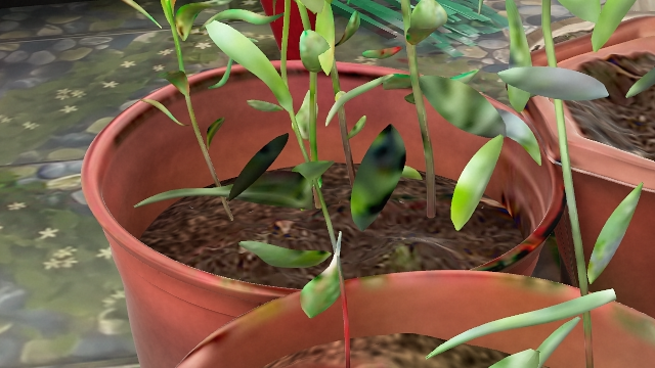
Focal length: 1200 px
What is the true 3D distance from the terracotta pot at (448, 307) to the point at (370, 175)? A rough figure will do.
28 cm
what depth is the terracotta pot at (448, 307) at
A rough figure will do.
70 cm
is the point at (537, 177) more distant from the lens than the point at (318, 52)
Yep
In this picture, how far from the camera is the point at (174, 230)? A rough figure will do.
92 cm
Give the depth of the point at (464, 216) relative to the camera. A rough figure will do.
45 cm
